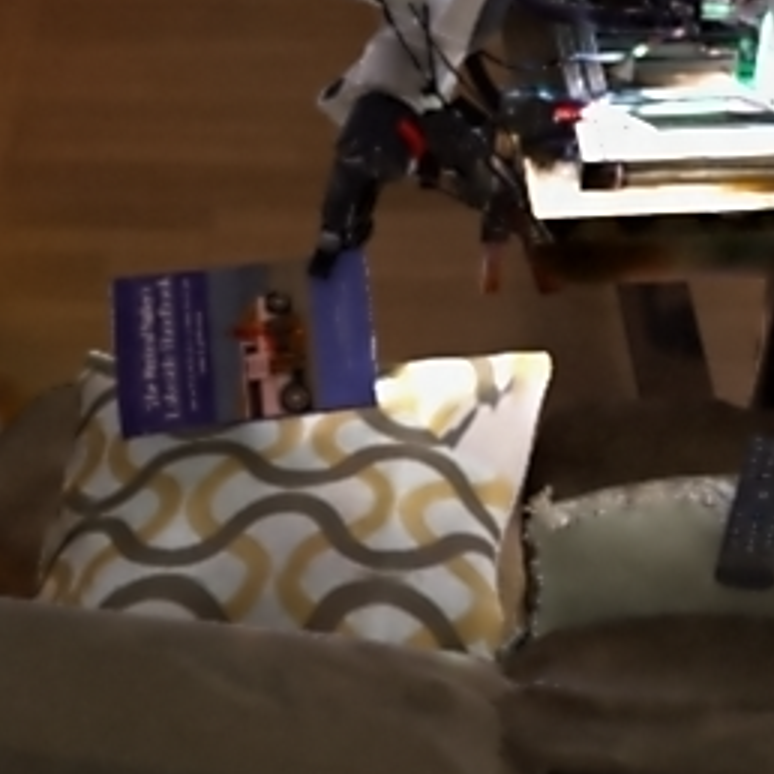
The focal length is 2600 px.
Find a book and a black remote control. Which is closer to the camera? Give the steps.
Book: pixel (298, 325), depth ≈ 233.0 cm
Black remote control: pixel (757, 499), depth ≈ 201.8 cm
Compare the depths: 201.8 < 233.0
Answer: black remote control
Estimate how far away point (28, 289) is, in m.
3.684
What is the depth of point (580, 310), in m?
3.593
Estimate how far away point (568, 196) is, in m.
2.531
